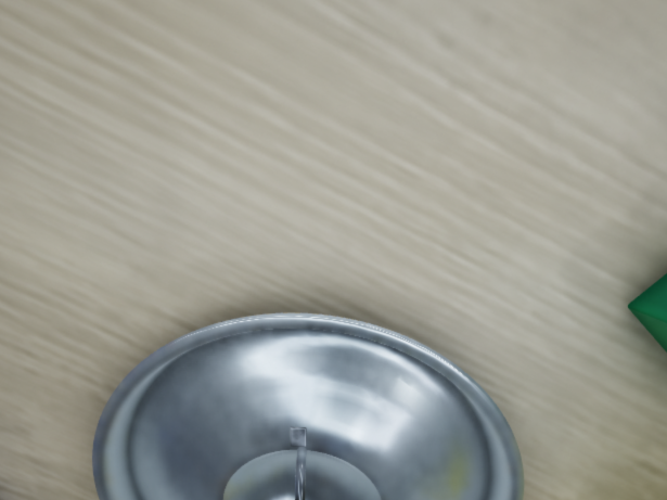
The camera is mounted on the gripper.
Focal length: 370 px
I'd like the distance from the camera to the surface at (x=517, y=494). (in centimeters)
9.9 cm.
